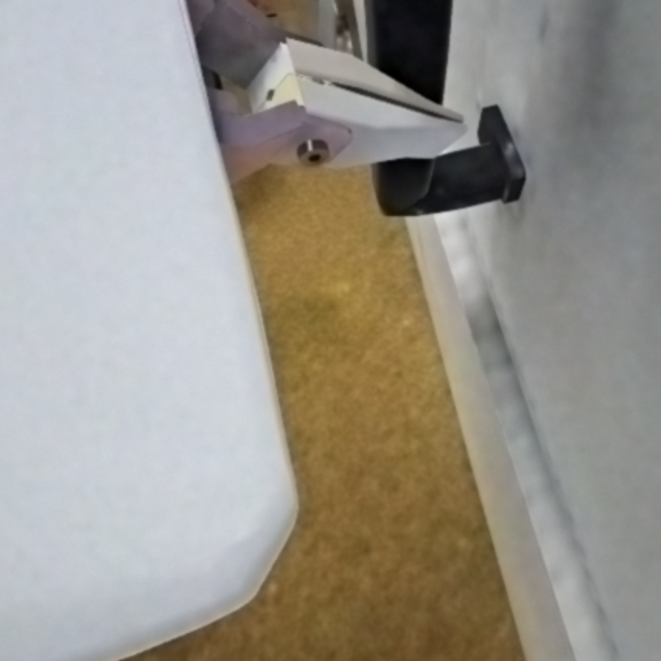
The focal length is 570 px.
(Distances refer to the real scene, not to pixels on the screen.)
Point (594,514) to point (384,431), how far? Use a full sentence.
A straight line from point (594,514) to point (384,431) would be 31.3 centimeters long.

Point (59,305) to point (652,423), how far? Use a full sentence.
A straight line from point (59,305) to point (652,423) would be 16.6 centimeters long.

Point (146,290) to point (383,514), how far? Use a full sentence.
A straight line from point (146,290) to point (383,514) would be 48.1 centimeters long.

please estimate depth for point (652,423)
Tell me briefly.
From the lens, point (652,423) is about 17.3 centimeters away.

In this image, is point (59,305) over 20 centimeters away from the camera? (Y/N)
N

Pick the farther one: point (384,431) or point (146,290). Use a full sentence.
Of point (384,431) and point (146,290), the one sitting further away is point (384,431).

